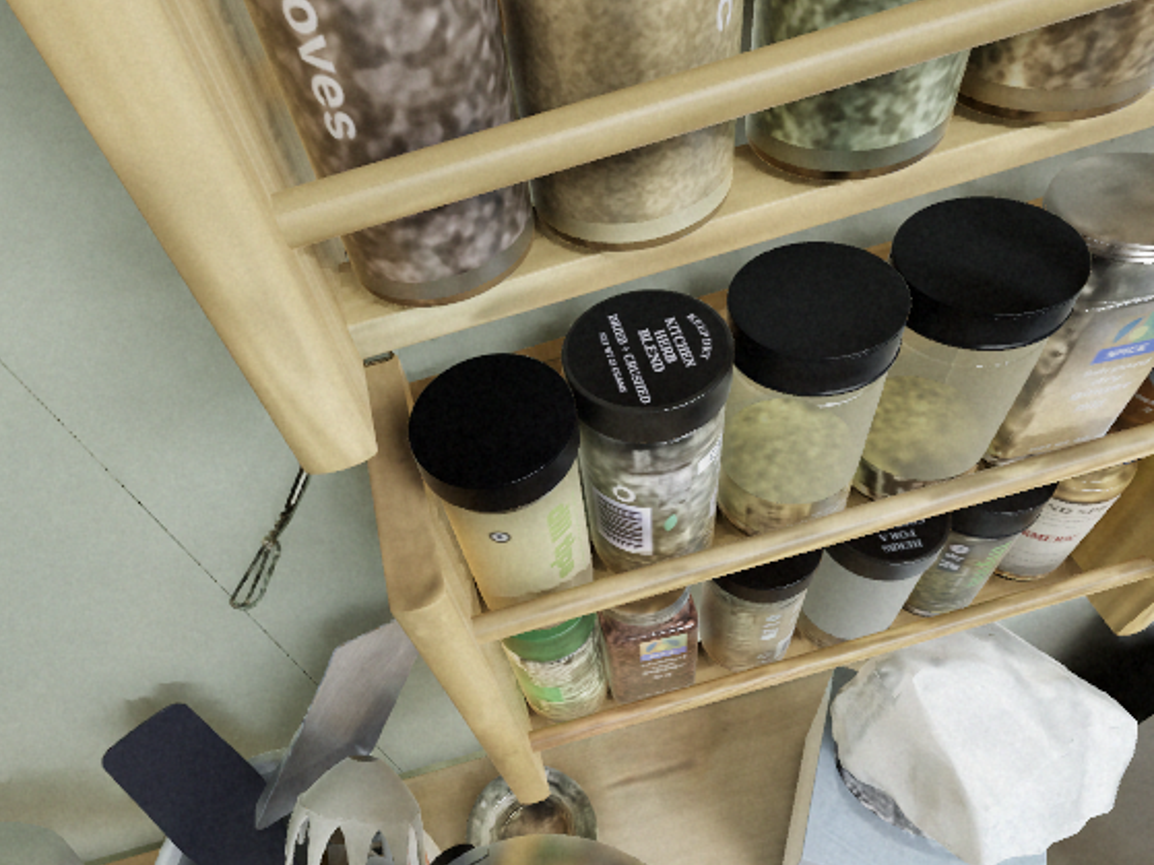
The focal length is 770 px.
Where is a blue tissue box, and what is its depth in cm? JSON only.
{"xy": [958, 847], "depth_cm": 36.0}
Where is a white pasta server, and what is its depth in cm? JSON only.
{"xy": [335, 799], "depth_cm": 29.6}
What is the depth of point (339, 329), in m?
0.161
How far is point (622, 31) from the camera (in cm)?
13.1
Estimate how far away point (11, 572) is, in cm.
31.9
